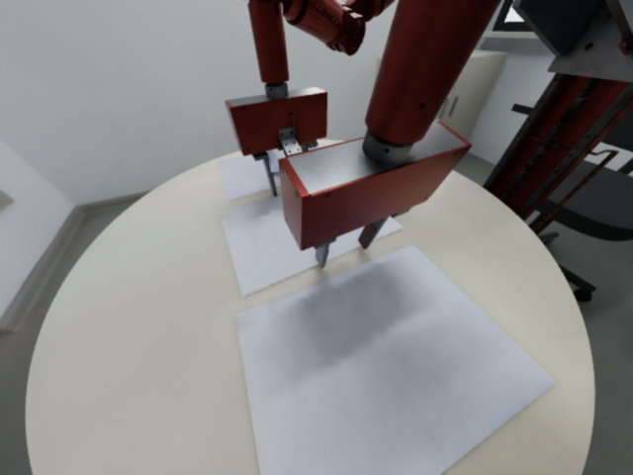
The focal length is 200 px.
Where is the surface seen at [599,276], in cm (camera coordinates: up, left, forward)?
(-20.2, -146.5, 104.6)

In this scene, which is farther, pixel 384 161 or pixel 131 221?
pixel 131 221

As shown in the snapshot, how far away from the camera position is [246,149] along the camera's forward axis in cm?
34.2

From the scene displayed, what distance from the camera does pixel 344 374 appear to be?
0.21m

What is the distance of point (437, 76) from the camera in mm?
101

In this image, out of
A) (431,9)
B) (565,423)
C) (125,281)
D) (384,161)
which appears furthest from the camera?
(125,281)

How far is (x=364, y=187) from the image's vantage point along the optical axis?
0.15 meters

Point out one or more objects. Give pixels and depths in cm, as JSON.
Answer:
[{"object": "white paper sheet", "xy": [330, 387], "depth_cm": 20.7}]

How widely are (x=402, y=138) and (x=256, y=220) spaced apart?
31.3cm

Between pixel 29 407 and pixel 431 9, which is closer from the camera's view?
pixel 431 9

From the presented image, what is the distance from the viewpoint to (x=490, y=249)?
0.33m

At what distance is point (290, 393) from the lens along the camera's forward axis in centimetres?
20.5

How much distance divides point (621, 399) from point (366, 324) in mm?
1207

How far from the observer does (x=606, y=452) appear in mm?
628

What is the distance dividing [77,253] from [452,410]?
1956 millimetres

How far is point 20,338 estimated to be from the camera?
0.92 m

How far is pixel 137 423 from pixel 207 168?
52.1cm

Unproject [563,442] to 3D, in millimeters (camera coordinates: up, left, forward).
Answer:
(-180, -216, 177)
